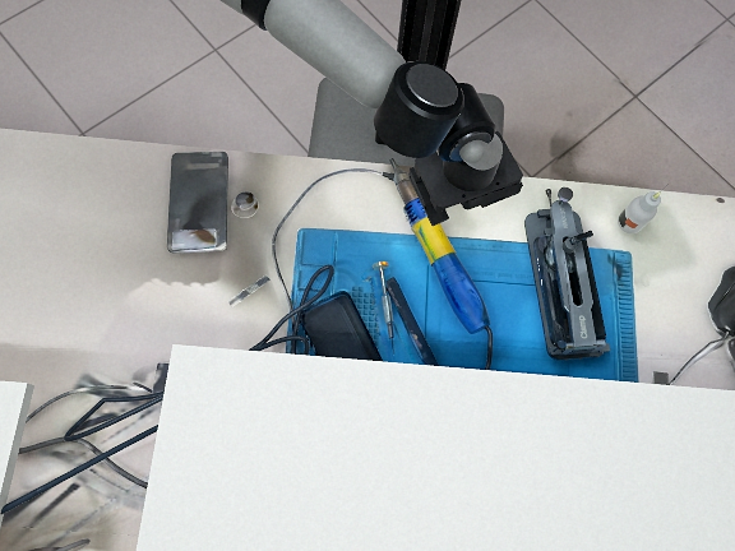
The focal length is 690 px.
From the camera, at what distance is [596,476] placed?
2.012 feet

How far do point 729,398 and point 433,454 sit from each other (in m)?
0.288

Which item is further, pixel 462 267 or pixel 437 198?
pixel 462 267

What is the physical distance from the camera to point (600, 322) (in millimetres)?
876

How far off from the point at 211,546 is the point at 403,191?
50.3 centimetres

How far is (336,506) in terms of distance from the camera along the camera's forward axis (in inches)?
23.62

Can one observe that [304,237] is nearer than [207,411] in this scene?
No

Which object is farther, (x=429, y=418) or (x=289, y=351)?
(x=289, y=351)

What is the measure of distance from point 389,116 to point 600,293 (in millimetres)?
469

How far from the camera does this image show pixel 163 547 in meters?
0.587

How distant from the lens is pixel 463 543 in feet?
1.945

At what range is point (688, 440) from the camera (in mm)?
625

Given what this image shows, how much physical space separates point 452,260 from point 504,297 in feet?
0.298

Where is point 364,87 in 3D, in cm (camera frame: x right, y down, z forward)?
(-0.2, -15.7, 57.7)

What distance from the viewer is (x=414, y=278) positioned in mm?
907

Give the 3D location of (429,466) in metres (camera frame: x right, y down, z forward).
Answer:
(0.055, 0.169, 0.613)

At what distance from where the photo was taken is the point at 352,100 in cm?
169.9
